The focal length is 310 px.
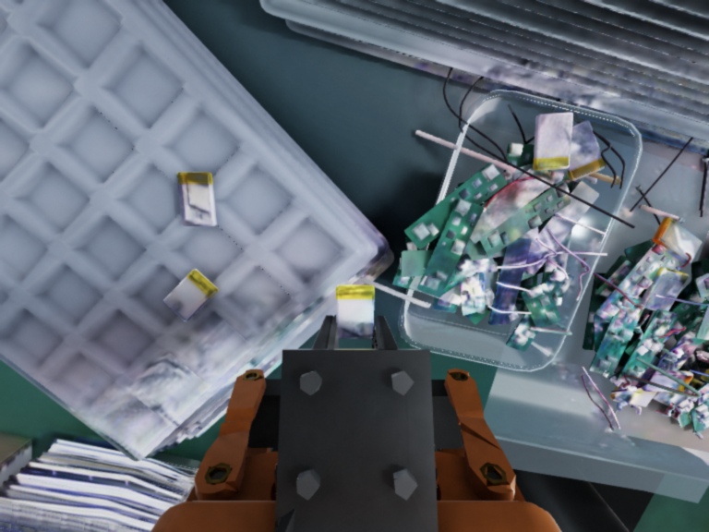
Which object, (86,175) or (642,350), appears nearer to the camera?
(86,175)

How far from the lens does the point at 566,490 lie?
1.826 feet

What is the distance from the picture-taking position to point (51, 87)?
0.19 metres

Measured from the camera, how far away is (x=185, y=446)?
1.11 metres

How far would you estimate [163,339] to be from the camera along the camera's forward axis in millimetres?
222

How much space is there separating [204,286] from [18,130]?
0.14 metres

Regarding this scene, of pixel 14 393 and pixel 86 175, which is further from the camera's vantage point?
pixel 14 393

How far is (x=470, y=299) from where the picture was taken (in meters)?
0.23

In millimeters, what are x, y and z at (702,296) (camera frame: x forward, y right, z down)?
(227, 251, 22)

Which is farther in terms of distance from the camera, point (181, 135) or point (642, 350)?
point (642, 350)

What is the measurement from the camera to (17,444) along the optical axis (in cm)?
106.8

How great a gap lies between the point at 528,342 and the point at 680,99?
6.91 inches

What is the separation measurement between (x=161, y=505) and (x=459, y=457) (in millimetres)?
1253

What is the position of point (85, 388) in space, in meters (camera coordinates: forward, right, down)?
(0.238, -0.204, 0.093)

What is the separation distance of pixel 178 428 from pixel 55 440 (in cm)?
120.6

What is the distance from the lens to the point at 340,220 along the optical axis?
0.21 metres

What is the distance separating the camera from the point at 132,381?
0.23m
